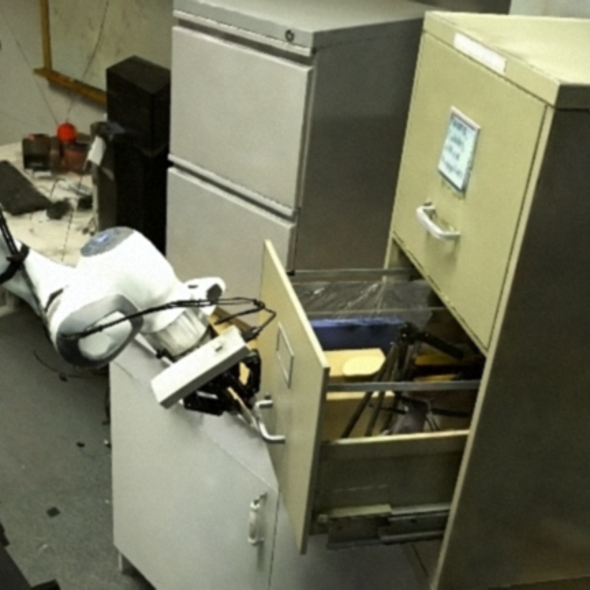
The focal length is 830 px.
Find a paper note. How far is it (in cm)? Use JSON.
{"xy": [451, 174], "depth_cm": 107.2}
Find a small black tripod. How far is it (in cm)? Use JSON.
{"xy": [407, 333], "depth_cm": 118.1}
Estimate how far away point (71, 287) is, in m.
1.024
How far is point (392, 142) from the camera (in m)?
1.749
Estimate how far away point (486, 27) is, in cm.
107.9
